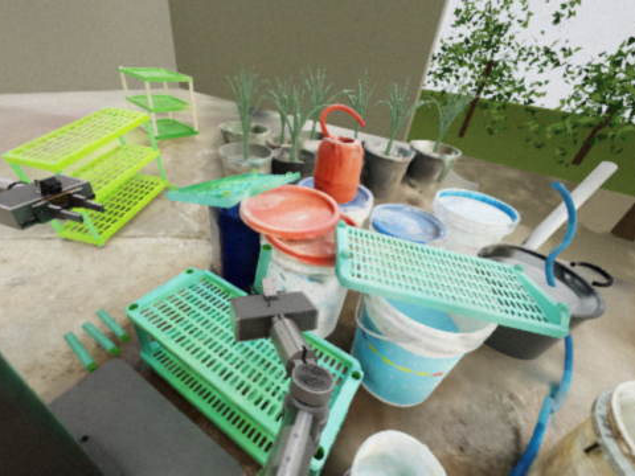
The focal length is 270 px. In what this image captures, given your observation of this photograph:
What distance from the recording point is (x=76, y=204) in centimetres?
55.1

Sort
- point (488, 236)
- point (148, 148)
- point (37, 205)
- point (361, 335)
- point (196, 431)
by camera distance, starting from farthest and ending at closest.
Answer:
point (148, 148), point (488, 236), point (361, 335), point (196, 431), point (37, 205)

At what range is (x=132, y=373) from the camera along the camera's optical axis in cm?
71.7

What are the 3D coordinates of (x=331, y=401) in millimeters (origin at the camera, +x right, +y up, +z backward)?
(26, -336, -562)

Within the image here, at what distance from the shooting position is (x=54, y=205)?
521mm

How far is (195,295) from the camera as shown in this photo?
0.736 m

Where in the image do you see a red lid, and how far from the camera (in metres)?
(271, 205), 0.881 metres

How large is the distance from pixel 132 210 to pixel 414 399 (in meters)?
1.403

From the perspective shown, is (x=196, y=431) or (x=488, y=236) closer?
(x=196, y=431)

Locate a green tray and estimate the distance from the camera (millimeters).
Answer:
(557, 319), 653 millimeters

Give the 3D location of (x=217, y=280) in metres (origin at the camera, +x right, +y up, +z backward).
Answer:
(-0.296, -0.128, -0.790)

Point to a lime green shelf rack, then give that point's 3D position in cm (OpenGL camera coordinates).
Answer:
[94,238], at (-95.1, -0.5, -112.1)

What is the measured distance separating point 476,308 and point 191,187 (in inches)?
33.00

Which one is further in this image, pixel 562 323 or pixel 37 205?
pixel 562 323

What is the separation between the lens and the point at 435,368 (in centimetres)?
66.8

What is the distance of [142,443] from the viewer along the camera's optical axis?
59.8 centimetres

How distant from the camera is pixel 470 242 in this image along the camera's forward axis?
114.1 cm

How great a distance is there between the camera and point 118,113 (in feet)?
4.091

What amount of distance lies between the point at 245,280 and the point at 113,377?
0.472 metres

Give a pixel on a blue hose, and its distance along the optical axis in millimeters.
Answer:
[548,401], 858 millimeters

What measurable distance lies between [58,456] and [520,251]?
1409 millimetres
